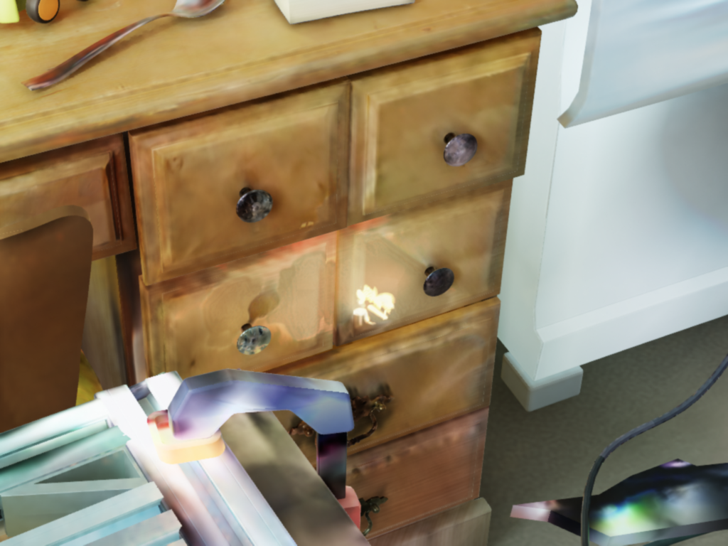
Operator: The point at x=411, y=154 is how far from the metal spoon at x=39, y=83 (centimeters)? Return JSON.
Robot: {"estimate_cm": 31.4}
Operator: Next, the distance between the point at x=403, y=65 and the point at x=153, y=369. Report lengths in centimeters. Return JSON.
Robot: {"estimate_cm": 33.9}
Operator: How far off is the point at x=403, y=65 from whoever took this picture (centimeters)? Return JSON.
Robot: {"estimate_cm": 117.5}
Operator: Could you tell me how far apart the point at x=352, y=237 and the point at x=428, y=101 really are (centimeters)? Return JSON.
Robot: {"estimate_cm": 15.1}
